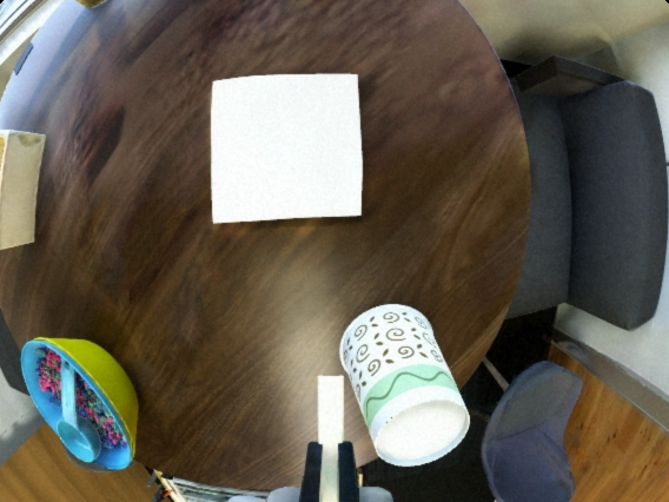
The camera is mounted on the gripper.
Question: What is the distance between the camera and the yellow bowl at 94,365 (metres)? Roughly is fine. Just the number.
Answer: 0.20

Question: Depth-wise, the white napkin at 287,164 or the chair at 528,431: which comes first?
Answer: white napkin

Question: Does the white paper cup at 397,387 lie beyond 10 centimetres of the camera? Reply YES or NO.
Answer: YES

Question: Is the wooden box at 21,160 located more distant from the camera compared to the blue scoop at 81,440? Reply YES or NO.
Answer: NO

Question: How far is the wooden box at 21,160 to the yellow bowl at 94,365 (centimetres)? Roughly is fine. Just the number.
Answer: 24

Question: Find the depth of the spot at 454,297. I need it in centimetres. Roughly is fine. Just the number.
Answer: 24

